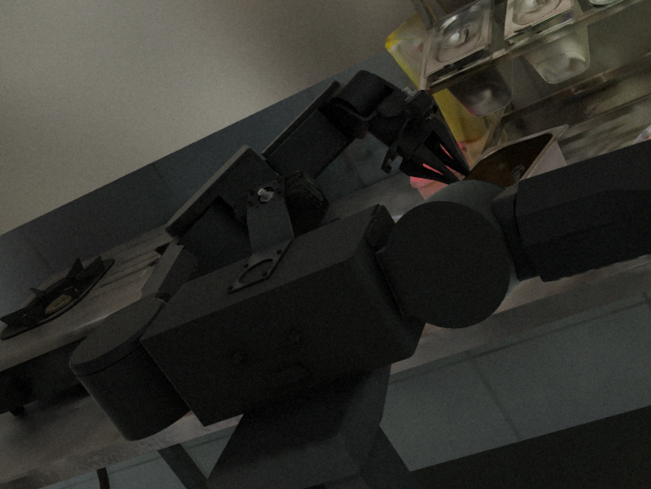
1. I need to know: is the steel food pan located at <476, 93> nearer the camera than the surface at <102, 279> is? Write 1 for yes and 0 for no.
1
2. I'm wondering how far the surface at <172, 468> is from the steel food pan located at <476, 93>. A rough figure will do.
Roughly 5 ft.
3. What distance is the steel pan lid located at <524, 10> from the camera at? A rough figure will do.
Roughly 5 ft.
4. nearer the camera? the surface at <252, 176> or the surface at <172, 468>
The surface at <252, 176>.
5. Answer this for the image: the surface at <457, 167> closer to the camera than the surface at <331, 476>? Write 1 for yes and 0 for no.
0
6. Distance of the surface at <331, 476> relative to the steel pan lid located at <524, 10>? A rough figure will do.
Roughly 3 ft.
